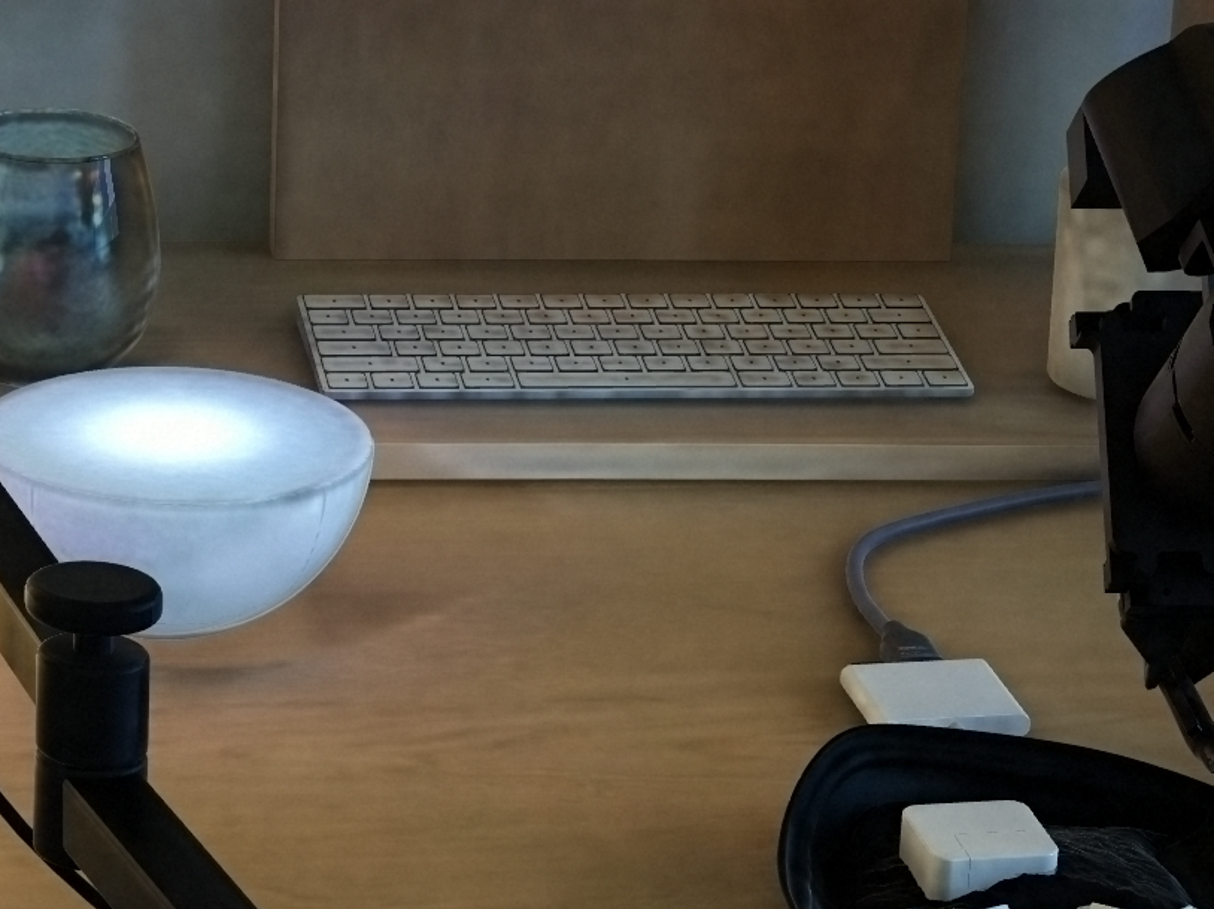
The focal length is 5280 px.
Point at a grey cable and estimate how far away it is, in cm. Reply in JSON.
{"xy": [898, 640], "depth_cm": 196.9}
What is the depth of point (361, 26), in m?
2.296
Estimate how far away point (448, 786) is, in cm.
185.5
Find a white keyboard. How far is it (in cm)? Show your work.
Pixel: (430, 331)
Edge pixels: (304, 346), (951, 346)
Apparent size = 951 − 304 = 647 px
Physical size ≈ 27.5 cm
Depth = focal length × physical size / apparent size = 5280 × 27.5 / 647 = 224.4 cm
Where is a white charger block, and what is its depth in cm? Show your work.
Pixel: (938, 853)
Edge pixels: (899, 854), (1055, 846)
Apparent size = √((1055 − 899)² + (854 − 846)²) = 156 px
Physical size ≈ 5.5 cm
Depth = focal length × physical size / apparent size = 5280 × 5.5 / 156 = 186.2 cm
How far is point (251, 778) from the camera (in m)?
1.854
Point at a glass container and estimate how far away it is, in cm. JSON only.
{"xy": [2, 289], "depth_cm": 212.3}
